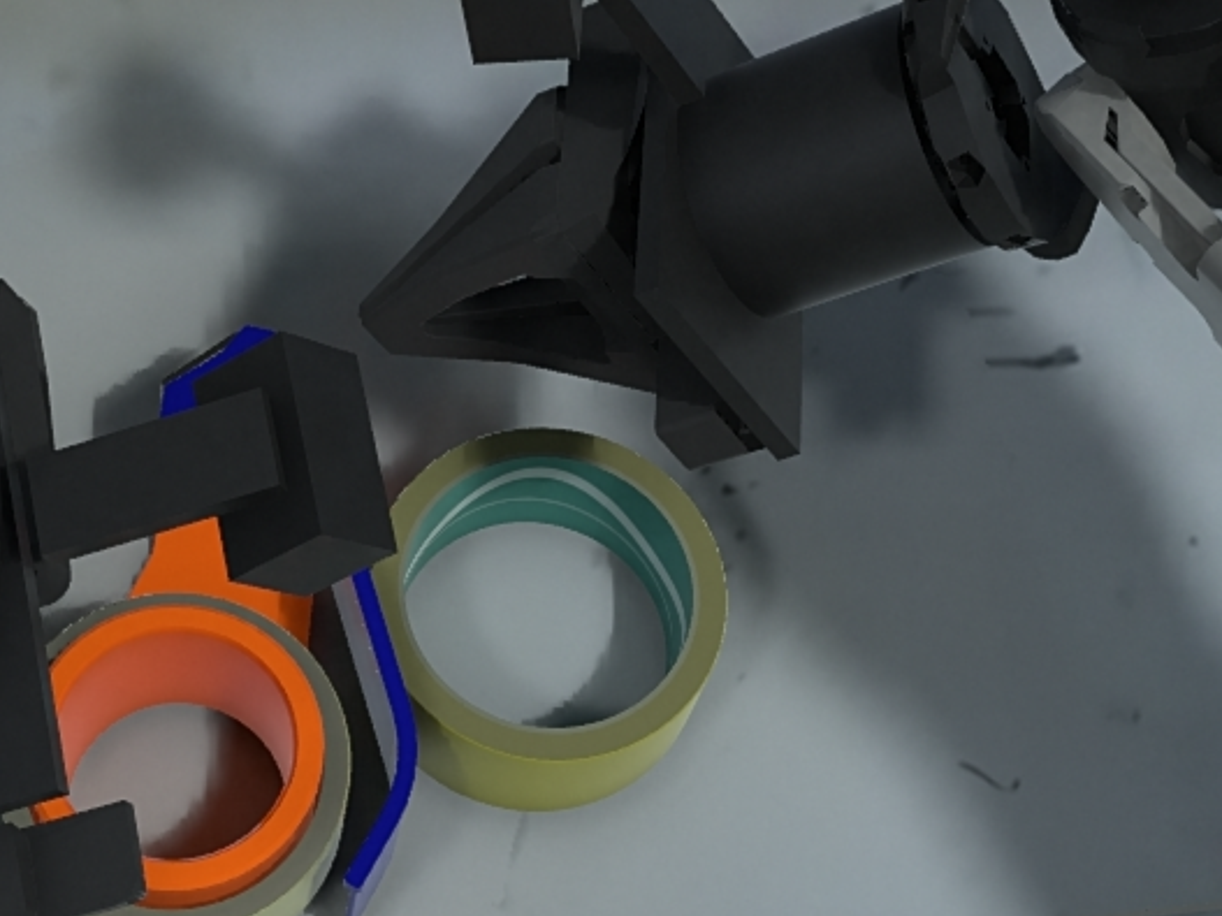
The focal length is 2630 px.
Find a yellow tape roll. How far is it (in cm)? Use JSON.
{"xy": [634, 743], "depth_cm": 67.4}
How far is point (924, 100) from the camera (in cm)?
54.7
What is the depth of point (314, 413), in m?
0.49
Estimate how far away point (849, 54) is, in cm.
56.4
